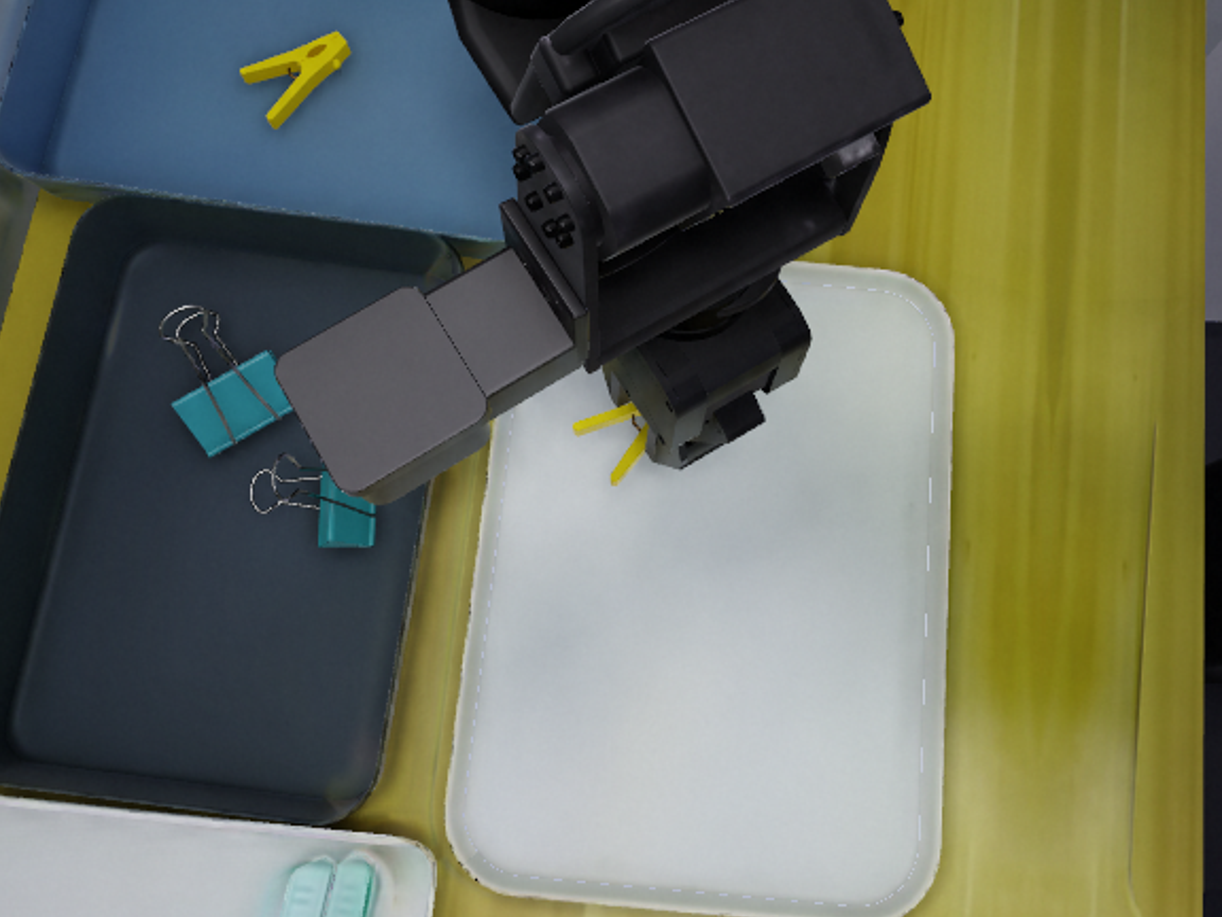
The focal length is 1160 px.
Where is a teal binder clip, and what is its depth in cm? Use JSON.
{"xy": [253, 402], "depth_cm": 55.5}
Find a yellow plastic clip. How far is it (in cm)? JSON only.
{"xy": [317, 66], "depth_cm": 60.0}
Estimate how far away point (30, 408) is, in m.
0.52
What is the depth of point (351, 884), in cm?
50.3
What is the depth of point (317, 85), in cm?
60.9
